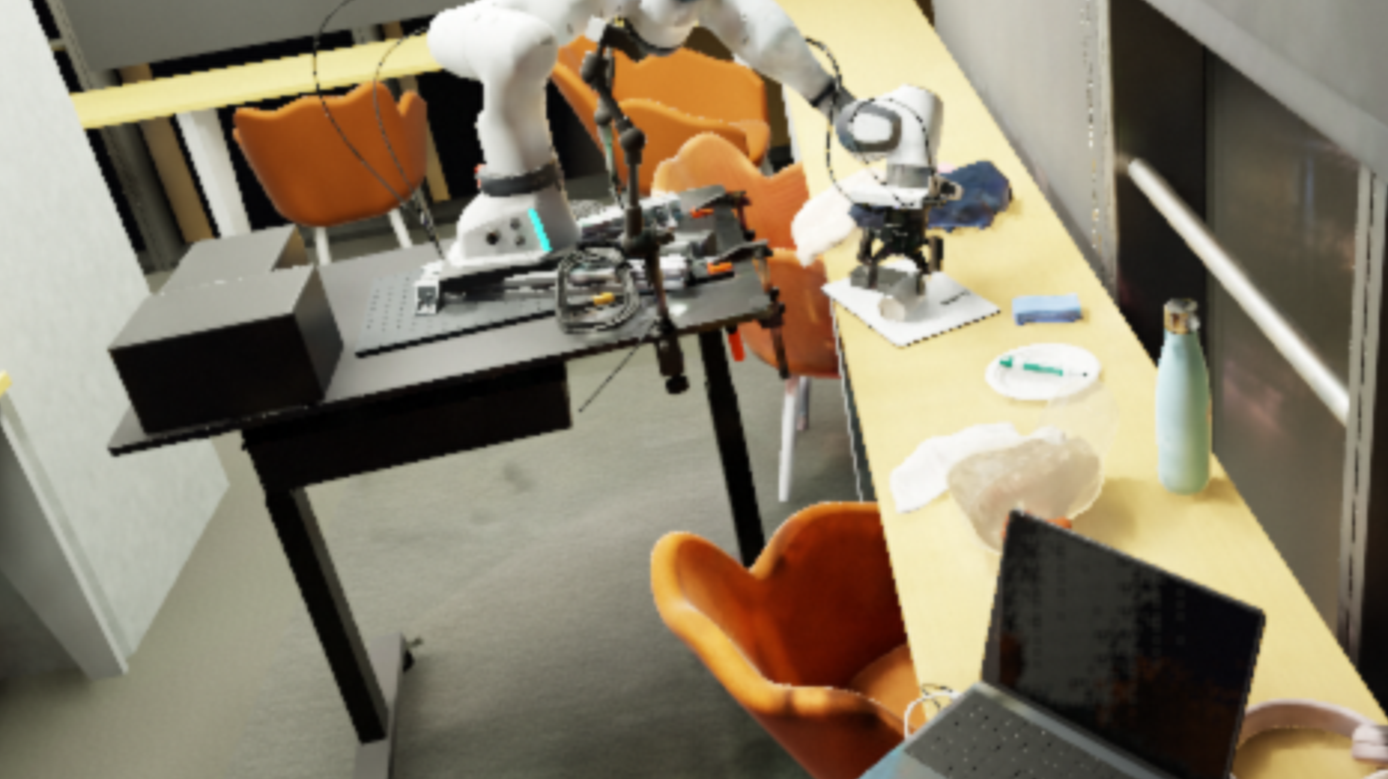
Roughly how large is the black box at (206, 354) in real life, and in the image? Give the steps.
Real size ≈ 31.7 cm
Edges: (117, 372), (337, 328)
Apparent size = √((337 − 117)² + (372 − 328)²) = 224 px
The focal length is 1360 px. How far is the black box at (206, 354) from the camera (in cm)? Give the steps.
Depth = focal length × real size / apparent size = 1360 × 31.7 / 224 = 192.5 cm
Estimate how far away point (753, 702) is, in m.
1.50
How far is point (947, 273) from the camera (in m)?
2.49
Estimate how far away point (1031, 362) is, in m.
2.09
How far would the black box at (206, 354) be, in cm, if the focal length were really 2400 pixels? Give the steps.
Depth = focal length × real size / apparent size = 2400 × 31.7 / 224 = 339.6 cm
